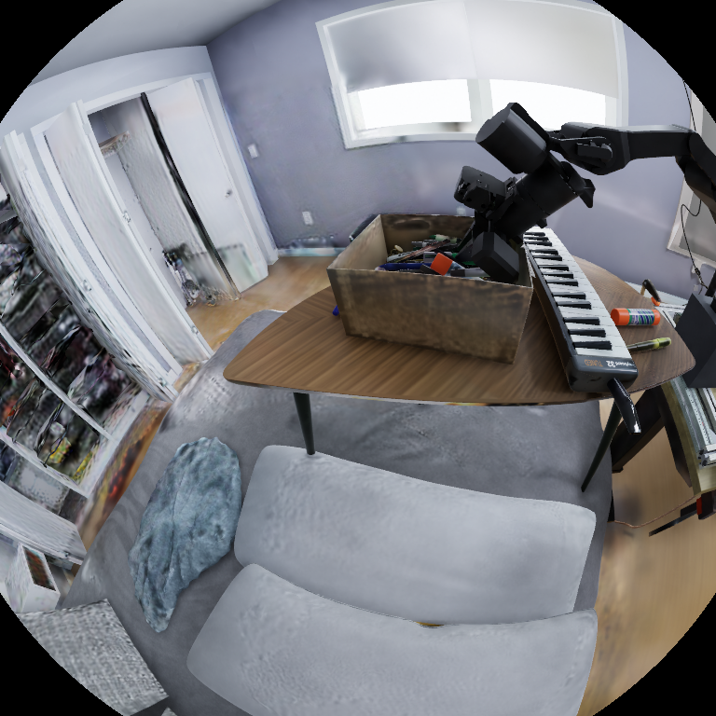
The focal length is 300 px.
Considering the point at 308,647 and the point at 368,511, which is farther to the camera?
the point at 368,511

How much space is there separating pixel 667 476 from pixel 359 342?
1.664 metres

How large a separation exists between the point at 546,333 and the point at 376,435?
588 mm

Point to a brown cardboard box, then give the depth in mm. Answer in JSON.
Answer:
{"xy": [416, 319], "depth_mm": 341}

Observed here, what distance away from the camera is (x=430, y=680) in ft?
0.723

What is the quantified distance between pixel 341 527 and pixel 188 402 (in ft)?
2.945

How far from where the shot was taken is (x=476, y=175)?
0.944 ft

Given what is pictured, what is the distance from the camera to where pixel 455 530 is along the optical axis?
0.461 metres

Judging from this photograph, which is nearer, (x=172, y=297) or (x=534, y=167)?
(x=534, y=167)

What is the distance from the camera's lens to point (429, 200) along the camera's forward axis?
1.959 metres

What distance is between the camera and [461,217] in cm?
40.3

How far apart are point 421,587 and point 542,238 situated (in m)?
0.669

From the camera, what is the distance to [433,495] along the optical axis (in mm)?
541

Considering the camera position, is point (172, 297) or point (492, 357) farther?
point (172, 297)

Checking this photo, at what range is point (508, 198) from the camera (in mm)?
272

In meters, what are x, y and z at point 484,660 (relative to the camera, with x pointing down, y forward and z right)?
(0.420, 0.225, 0.175)

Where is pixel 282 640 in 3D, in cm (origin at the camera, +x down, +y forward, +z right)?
(45.2, 30.7, -12.0)

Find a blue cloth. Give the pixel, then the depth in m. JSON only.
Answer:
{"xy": [196, 508], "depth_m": 0.720}

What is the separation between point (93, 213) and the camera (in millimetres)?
1083
